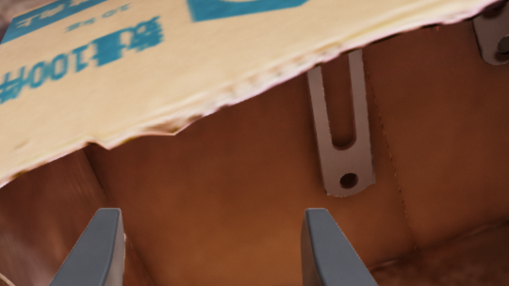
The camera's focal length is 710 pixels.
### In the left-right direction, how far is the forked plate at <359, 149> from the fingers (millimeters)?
74 millimeters to the right

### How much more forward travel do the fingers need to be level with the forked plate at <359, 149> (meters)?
0.160 meters

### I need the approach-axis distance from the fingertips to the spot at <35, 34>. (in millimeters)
130 millimeters

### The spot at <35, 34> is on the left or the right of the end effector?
left

